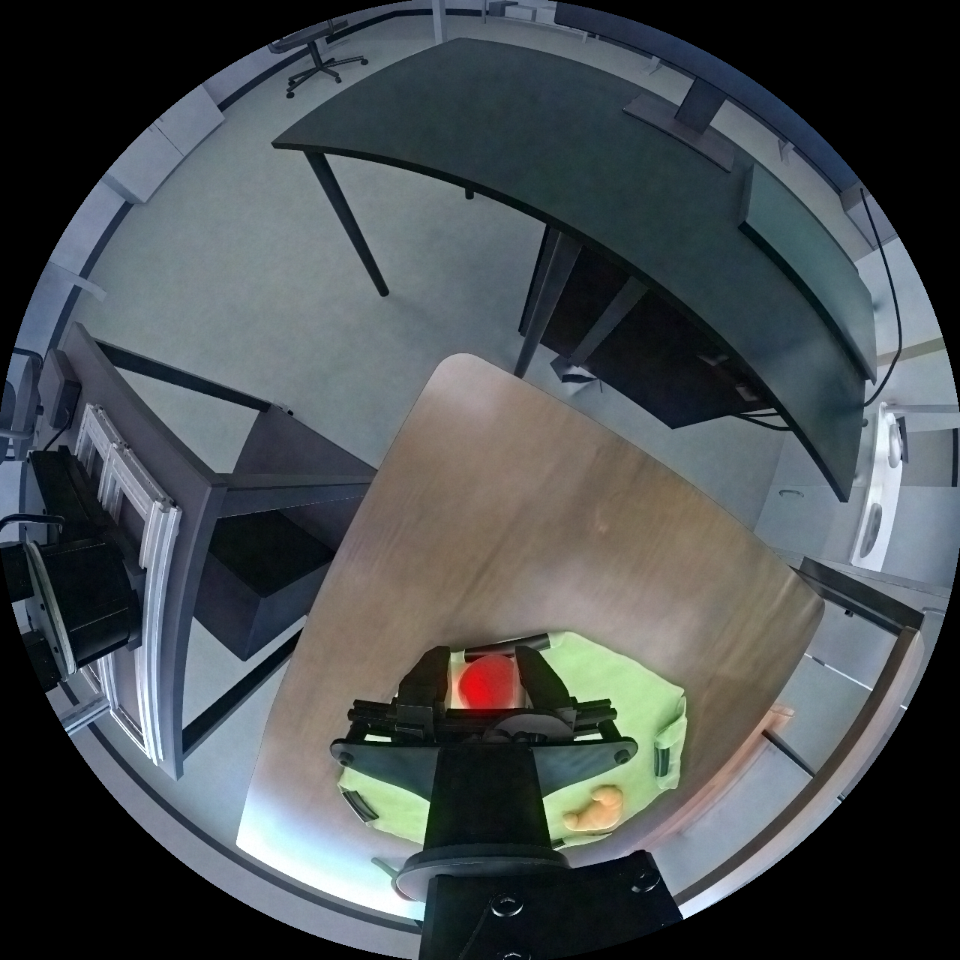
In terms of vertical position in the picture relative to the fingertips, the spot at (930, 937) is further down.
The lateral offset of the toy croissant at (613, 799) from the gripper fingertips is 4.5 in right.
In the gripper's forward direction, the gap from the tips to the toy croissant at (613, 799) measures 1.4 in.
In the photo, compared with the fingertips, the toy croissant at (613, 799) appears lower.
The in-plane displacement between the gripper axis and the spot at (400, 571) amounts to 1.9 in left and 1.4 in up.
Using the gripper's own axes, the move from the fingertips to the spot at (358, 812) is 4.5 in left, 8.5 in down and 1.6 in forward.
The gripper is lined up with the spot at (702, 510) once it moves 5.9 in right and 2.7 in up.
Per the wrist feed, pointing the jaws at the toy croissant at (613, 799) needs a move down.
